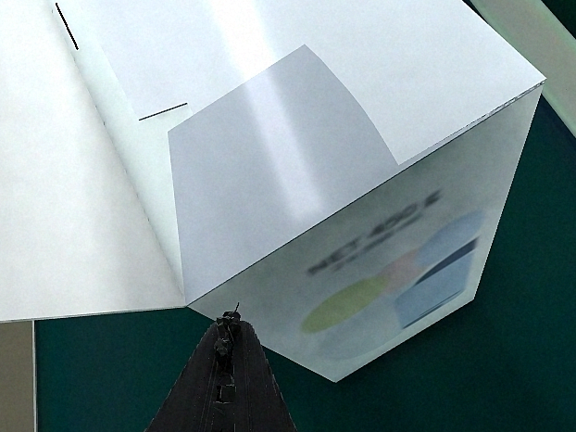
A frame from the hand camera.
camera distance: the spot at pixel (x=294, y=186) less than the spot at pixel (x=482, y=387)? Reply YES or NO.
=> YES
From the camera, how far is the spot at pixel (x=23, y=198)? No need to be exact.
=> 4 inches
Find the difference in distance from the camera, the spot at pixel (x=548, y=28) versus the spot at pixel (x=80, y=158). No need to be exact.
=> 10 inches
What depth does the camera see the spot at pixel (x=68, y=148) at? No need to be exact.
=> 5 inches
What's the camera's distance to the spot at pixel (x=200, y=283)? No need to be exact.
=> 5 inches
